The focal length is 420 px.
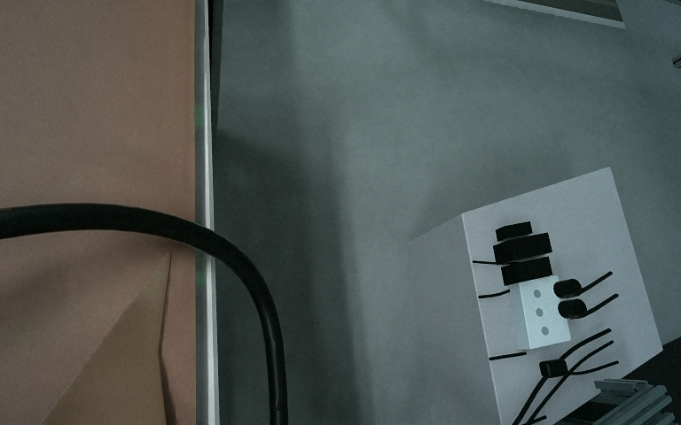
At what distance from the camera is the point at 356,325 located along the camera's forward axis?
3.227 feet

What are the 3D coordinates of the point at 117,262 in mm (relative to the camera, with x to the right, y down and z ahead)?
(-97, 22, 183)

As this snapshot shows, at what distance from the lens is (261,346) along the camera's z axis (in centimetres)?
90.8

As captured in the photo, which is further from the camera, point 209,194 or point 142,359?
point 209,194

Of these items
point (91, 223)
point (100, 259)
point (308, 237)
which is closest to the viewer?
point (91, 223)

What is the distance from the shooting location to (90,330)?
6.77 inches

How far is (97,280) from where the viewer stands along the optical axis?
178 millimetres

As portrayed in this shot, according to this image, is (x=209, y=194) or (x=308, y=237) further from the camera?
(x=308, y=237)

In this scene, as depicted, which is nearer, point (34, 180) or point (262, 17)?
point (34, 180)

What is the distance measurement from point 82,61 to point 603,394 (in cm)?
97.8

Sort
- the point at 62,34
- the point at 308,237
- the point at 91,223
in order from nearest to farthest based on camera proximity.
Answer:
1. the point at 91,223
2. the point at 62,34
3. the point at 308,237

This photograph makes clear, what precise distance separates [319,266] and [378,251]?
0.16m

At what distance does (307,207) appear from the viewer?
103.8 centimetres

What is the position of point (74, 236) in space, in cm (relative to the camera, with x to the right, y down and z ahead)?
(-11.4, 1.0, 18.1)

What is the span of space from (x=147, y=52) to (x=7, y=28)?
0.06m

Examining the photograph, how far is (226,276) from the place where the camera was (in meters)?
0.93

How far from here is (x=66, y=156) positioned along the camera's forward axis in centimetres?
19.0

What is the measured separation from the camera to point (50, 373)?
16.4 centimetres

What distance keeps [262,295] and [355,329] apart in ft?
2.64

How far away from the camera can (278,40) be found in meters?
1.17

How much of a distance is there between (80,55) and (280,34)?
1.06 m

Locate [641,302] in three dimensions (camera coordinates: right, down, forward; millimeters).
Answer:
(659, 197, 922)

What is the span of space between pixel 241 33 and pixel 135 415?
1.15 metres
